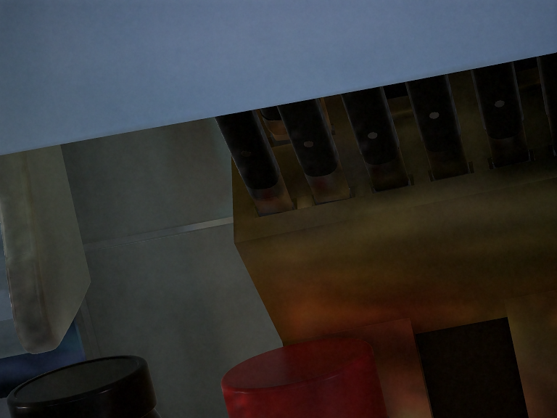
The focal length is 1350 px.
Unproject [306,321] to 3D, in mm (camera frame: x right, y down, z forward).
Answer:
(8, 33, 393)

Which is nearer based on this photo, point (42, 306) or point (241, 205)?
point (241, 205)

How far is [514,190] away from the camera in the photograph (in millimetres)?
351

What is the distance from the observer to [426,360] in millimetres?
401

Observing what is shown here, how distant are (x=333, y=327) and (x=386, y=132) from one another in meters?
0.080

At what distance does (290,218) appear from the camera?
1.189ft

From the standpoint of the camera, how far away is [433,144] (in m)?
0.340

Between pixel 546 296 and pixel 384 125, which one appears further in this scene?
pixel 546 296

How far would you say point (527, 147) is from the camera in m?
0.350

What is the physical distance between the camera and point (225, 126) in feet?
1.091

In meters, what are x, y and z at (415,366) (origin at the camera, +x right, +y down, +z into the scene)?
(0.040, 0.046, 0.396)

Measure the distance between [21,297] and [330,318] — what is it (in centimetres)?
17.7

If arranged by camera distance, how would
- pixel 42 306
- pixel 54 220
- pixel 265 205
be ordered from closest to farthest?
pixel 265 205
pixel 42 306
pixel 54 220

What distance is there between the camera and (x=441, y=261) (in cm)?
37.3

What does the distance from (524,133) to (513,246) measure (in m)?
0.039

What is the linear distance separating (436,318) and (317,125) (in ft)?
0.288

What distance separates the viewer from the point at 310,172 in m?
0.347

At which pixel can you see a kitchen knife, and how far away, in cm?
[255, 178], 34.8 cm
